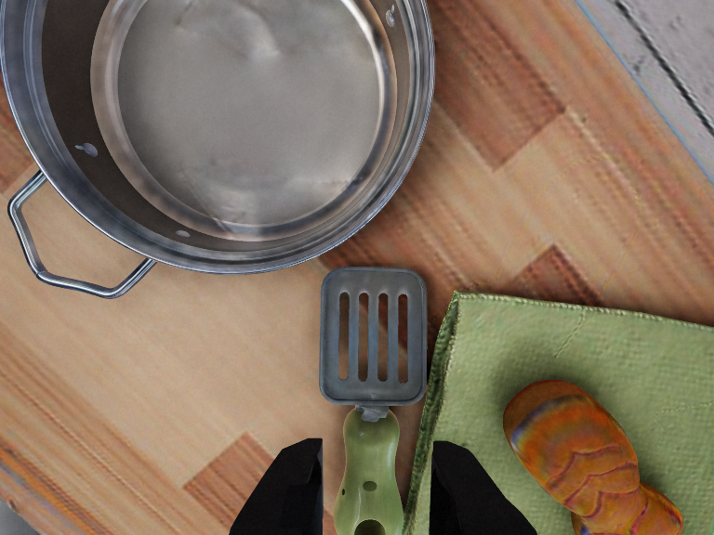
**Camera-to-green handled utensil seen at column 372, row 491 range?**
0.141 meters

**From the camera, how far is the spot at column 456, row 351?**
0.142 meters

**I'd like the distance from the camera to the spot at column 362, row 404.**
0.135 meters

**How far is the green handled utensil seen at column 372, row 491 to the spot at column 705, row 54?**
0.153 meters

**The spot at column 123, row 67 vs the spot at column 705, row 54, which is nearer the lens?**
the spot at column 705, row 54

